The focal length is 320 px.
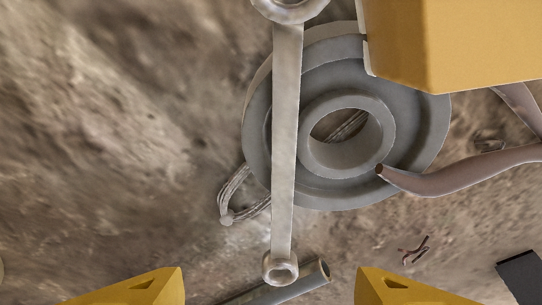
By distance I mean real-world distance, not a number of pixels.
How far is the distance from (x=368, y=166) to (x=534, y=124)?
12.4 centimetres

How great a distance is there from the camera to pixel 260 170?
8.03 inches

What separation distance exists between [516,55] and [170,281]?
14.2 cm

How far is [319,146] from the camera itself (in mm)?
220

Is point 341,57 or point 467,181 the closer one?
point 341,57

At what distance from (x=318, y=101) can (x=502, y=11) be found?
0.291 feet

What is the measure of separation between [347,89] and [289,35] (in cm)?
5.0

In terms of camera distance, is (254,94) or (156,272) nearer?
(156,272)

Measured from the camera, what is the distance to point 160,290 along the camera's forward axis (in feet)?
0.242

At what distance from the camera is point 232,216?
27.4 cm

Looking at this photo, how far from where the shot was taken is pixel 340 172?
0.670 ft

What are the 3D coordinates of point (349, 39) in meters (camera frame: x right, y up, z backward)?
(0.038, 0.055, -0.157)

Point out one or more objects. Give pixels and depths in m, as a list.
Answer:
- spanner (286, 97): 0.164 m
- brownish pliers (442, 184): 0.205 m

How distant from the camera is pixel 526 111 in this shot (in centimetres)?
21.2

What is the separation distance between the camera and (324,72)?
0.175 meters

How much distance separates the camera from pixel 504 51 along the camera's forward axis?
0.119 m

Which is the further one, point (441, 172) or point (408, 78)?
point (441, 172)

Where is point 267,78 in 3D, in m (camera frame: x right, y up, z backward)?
(-0.002, 0.039, -0.168)
